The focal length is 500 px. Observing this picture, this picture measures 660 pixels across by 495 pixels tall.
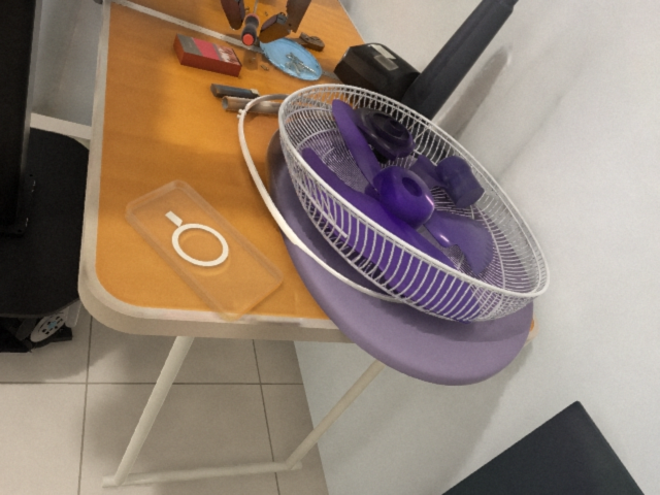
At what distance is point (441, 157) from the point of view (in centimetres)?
86.4

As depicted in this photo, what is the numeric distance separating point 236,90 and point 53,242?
504mm

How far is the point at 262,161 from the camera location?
672 mm

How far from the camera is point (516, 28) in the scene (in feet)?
2.785

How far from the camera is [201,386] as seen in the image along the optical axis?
1187 mm

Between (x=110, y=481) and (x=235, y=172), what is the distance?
69.0cm

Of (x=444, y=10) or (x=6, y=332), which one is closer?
(x=6, y=332)

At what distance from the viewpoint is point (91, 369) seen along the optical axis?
3.588 ft

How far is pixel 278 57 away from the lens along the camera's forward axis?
3.016ft

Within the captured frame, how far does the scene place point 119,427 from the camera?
40.88 inches

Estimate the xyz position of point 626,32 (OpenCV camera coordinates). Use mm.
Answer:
(401, -291, 676)

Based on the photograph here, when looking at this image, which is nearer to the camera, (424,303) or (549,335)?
(424,303)

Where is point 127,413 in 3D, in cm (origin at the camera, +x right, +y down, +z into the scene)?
(-43.2, 35.3, 106.6)

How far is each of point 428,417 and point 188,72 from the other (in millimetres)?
706

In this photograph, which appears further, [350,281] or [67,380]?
[67,380]

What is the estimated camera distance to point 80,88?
1519mm

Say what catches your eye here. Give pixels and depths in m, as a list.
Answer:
- long screwdriver (254, 24): 0.850 m
- clear phone case (180, 223): 0.519 m
- red cigarette pack (185, 53): 0.736 m
- purple cylinder (459, 179): 0.766 m
- white fan guard (285, 140): 0.552 m

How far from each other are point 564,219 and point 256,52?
1.953 ft
